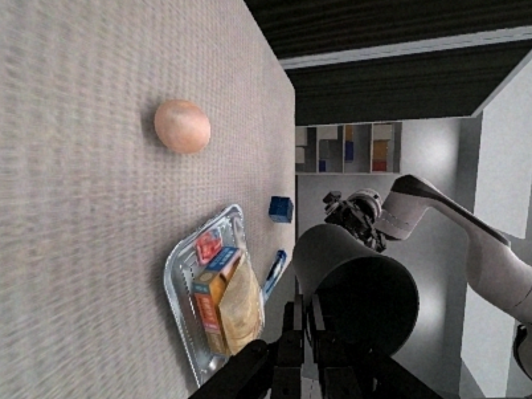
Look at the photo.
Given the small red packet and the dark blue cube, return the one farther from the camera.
dark blue cube
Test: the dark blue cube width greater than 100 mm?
No
